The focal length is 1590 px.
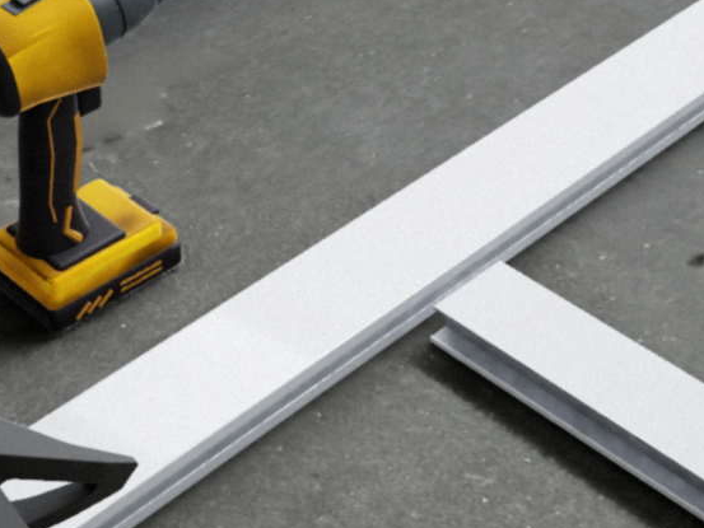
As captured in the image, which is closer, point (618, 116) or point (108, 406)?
point (108, 406)

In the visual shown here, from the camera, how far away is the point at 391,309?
1.095 m

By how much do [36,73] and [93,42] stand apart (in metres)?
0.045

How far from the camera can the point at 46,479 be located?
0.459 metres

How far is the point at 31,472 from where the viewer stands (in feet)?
1.475

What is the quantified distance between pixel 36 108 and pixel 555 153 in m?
0.422

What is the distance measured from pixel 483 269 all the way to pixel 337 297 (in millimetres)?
127

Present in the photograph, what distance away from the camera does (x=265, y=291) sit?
1.103 m

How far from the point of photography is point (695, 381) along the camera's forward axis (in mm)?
1056

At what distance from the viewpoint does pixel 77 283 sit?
1101 millimetres

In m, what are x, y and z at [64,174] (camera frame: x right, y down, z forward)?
(-0.194, -0.060, 1.068)

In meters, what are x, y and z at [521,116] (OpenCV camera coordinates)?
(0.135, -0.118, 1.280)

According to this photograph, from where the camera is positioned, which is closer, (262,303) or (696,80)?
(262,303)

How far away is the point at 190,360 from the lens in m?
1.047

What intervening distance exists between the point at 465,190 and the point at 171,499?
35.1cm

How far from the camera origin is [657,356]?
1.072 metres

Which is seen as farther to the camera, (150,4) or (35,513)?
(150,4)

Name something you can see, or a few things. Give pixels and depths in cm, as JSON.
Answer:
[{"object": "yellow power drill", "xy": [59, 28], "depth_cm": 98.8}, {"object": "long white bar", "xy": [377, 297], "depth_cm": 110.4}]
